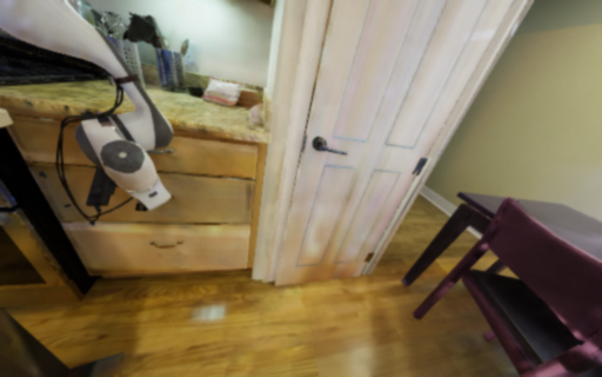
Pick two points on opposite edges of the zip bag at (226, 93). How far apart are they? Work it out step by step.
True size ≈ 16.6 cm
Endpoints: (206, 88), (239, 96)
Size in pixels = √((239 − 206)² + (96 − 88)²) = 34 px
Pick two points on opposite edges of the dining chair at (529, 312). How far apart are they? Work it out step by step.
True size ≈ 42.9 cm
Endpoints: (504, 348), (577, 246)
Size in pixels = √((577 − 504)² + (348 − 246)²) = 125 px
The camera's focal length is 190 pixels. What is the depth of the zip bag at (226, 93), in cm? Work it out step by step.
Distance from the camera = focal length × true size / size in pixels = 190 × 16.6 / 34 = 92.8 cm
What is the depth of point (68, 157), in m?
0.593
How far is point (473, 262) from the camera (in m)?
0.880
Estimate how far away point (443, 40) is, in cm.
62.5
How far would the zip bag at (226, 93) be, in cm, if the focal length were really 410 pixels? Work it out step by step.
Distance from the camera = focal length × true size / size in pixels = 410 × 16.6 / 34 = 200.2 cm
